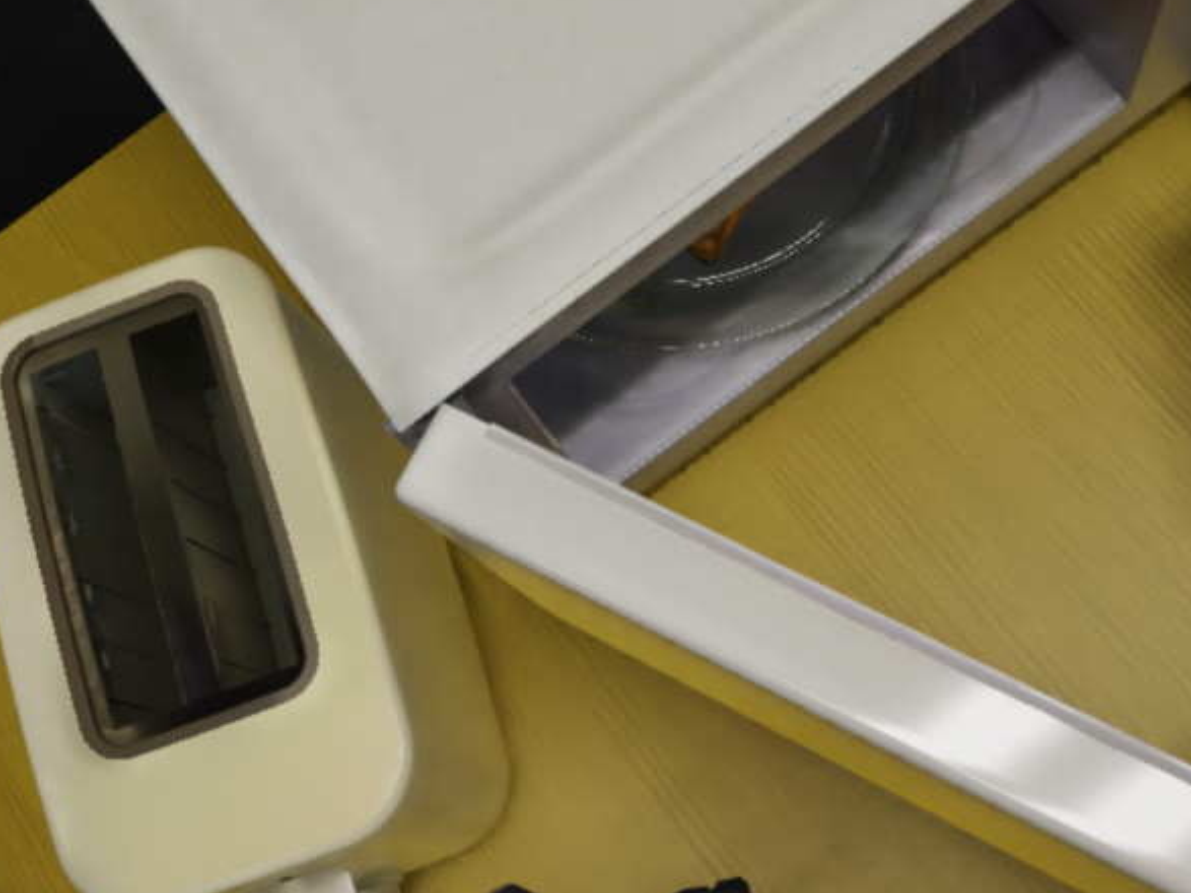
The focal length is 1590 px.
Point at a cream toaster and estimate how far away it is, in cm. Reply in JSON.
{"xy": [212, 569], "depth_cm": 57.3}
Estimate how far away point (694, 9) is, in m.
0.465
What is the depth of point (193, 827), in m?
0.522
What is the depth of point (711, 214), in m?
0.471
